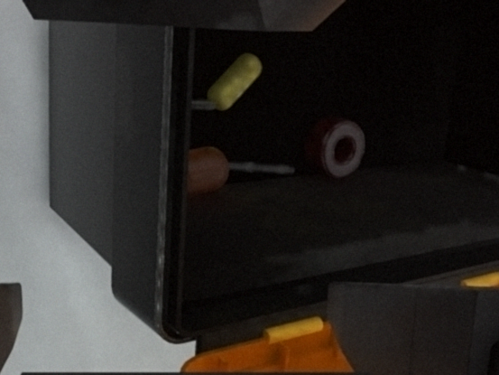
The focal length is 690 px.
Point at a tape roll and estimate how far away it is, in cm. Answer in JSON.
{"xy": [327, 147], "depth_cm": 44.4}
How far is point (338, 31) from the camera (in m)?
0.449
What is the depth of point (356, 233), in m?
0.360
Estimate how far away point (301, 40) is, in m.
0.435
